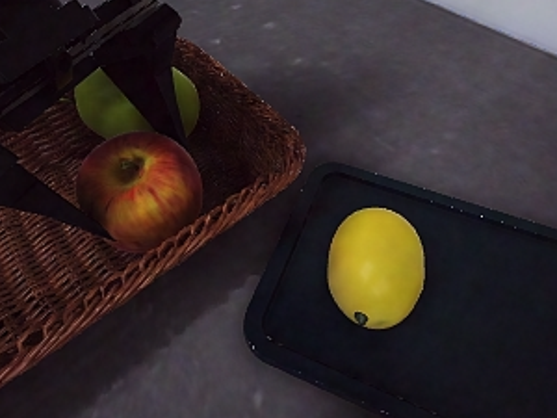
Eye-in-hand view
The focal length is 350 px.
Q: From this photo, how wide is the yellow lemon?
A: 2.1 in.
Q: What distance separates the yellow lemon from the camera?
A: 7.3 in.
